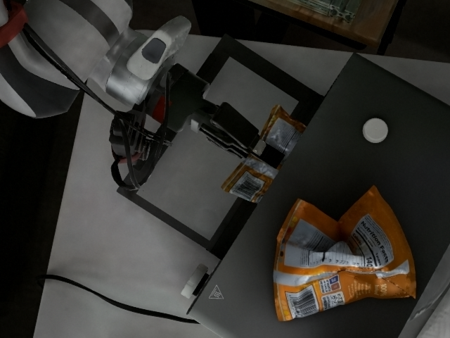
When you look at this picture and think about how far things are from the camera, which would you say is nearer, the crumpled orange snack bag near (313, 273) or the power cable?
crumpled orange snack bag
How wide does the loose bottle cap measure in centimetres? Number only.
2.8
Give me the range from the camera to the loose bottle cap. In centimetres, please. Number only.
65.4
